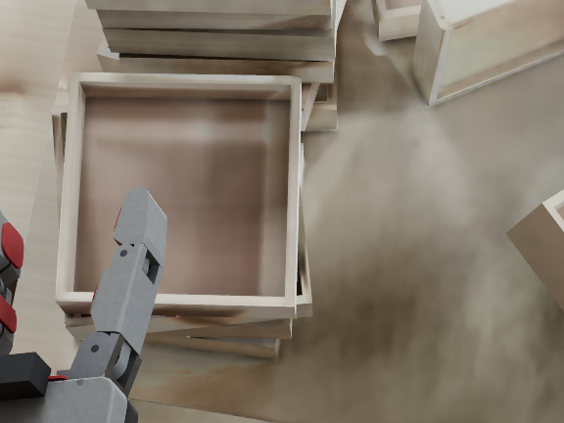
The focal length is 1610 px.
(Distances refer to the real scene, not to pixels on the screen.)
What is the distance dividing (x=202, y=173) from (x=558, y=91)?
0.414 metres

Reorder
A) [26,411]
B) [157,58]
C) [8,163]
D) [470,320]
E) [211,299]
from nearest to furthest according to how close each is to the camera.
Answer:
[26,411], [211,299], [157,58], [470,320], [8,163]

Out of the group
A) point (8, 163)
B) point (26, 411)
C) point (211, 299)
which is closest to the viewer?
point (26, 411)

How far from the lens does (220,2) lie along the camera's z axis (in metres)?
1.326

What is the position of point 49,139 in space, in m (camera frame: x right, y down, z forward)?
(-0.233, -0.072, 1.617)

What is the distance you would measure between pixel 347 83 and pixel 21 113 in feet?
1.145

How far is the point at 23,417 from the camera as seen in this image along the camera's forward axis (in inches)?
42.77

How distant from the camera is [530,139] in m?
1.604

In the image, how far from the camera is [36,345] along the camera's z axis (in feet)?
5.123

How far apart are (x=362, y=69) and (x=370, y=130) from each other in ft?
0.216

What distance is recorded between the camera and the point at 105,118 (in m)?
1.422

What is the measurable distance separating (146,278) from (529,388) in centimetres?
52.9

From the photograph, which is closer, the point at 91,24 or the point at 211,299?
the point at 211,299

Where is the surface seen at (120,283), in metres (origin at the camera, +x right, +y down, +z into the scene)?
(-0.113, 0.050, 1.127)

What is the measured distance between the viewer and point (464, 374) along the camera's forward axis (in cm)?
154.3

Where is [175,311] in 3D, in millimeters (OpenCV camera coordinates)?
(-90, 85, 1371)

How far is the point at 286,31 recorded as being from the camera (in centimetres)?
139.7

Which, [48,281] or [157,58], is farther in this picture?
[48,281]

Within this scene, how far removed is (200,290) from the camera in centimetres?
138.1

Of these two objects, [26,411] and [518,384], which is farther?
[518,384]

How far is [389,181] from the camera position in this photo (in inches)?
62.84

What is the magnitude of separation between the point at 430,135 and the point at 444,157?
0.085 feet

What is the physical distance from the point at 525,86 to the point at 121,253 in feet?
2.017
